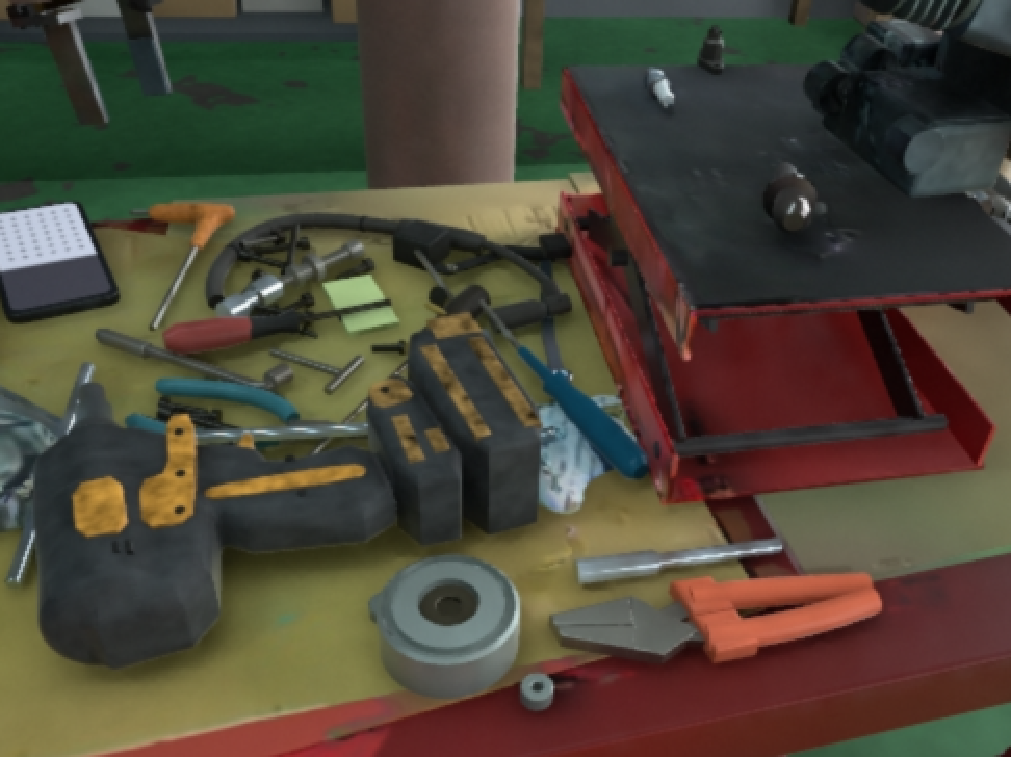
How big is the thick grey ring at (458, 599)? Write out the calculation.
Physical span ≈ 7.8 cm
Edge pixels: (444, 555), (444, 698)
Span in pixels = 698 − 555 = 143 px
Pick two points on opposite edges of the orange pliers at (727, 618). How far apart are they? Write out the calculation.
Physical span ≈ 18.5 cm
Edge pixels: (547, 625), (875, 613)
Span in pixels = √((875 − 547)² + (625 − 613)²) = 328 px
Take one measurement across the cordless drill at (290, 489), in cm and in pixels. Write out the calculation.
Physical span ≈ 26.3 cm
Edge pixels: (37, 562), (540, 418)
Span in pixels = √((540 − 37)² + (562 − 418)²) = 523 px
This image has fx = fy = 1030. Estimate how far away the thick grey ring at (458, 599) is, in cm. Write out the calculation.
Depth = focal length × physical span ÷ span in pixels = 1030 × 7.8 ÷ 143 = 56.2 cm
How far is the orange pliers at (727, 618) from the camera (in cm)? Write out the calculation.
Depth = focal length × physical span ÷ span in pixels = 1030 × 18.5 ÷ 328 = 58.1 cm
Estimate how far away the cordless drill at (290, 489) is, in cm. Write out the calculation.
Depth = focal length × physical span ÷ span in pixels = 1030 × 26.3 ÷ 523 = 51.8 cm
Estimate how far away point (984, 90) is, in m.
0.674
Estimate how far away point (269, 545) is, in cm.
55.8
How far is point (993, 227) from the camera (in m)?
0.647
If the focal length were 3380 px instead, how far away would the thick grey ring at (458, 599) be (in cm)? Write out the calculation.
Depth = focal length × physical span ÷ span in pixels = 3380 × 7.8 ÷ 143 = 184.4 cm
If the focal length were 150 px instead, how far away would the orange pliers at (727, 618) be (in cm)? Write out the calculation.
Depth = focal length × physical span ÷ span in pixels = 150 × 18.5 ÷ 328 = 8.5 cm
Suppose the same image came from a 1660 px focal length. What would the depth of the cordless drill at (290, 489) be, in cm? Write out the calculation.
Depth = focal length × physical span ÷ span in pixels = 1660 × 26.3 ÷ 523 = 83.5 cm
